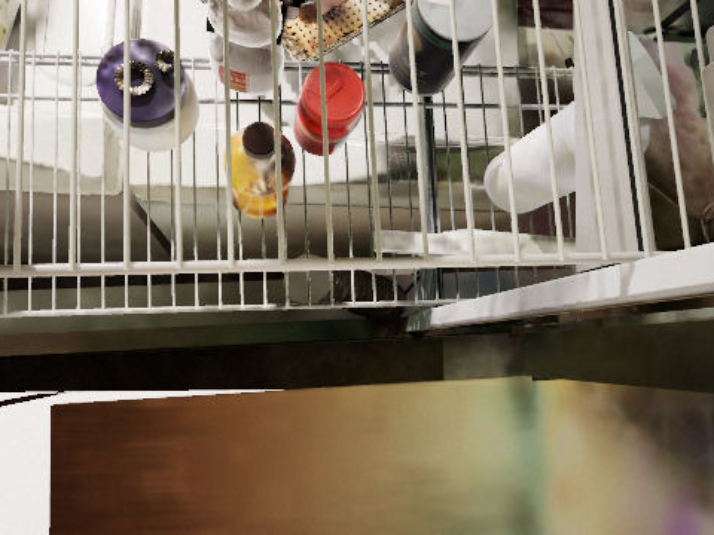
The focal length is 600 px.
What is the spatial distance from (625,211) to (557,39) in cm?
207.3

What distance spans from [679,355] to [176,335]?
126.2 centimetres

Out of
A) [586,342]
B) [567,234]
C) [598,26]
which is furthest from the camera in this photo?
[567,234]

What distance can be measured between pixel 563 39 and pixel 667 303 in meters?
0.999

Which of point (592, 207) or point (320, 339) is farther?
point (320, 339)

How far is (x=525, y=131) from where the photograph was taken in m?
2.121

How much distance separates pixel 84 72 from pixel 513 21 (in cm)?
77.1

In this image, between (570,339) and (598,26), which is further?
(570,339)

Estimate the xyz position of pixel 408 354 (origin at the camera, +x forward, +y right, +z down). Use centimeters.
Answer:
(194.2, 16.3, 27.9)

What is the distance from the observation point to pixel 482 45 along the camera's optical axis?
112.4 centimetres

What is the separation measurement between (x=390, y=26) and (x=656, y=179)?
58.11 inches

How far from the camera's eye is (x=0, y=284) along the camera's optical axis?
176.9 cm

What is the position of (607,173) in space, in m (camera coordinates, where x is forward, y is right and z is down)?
(0.374, 0.153, -0.058)

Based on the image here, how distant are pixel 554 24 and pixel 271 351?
153.1 cm

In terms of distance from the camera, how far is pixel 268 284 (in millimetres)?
1864

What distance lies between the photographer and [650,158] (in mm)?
2186

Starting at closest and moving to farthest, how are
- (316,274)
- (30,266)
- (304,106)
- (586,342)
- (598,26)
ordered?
1. (30,266)
2. (598,26)
3. (304,106)
4. (316,274)
5. (586,342)

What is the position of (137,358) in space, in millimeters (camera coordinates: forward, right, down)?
(1804, -663, 276)

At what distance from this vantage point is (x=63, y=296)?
1.760m

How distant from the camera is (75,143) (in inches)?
11.68

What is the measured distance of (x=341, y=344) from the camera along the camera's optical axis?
6.272 feet

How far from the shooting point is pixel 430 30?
620 mm

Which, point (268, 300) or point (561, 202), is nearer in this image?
point (268, 300)
